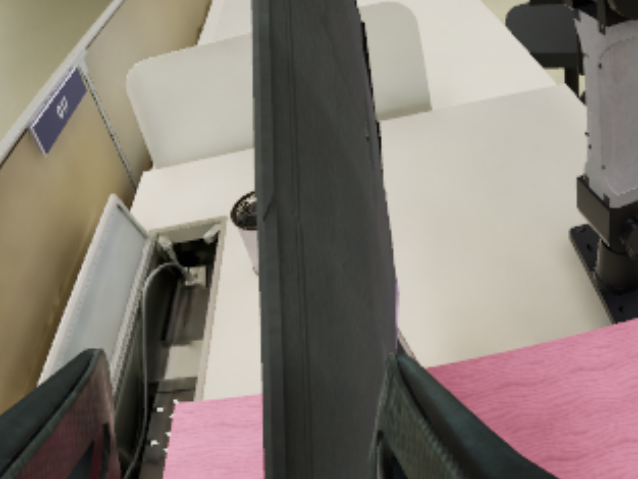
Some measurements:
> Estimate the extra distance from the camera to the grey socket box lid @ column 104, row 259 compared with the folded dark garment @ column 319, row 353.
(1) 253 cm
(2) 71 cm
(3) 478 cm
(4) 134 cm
2
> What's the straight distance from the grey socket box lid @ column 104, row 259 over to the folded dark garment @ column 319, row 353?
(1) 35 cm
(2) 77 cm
2
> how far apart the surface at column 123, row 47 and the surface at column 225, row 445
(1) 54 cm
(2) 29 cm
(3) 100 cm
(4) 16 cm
3
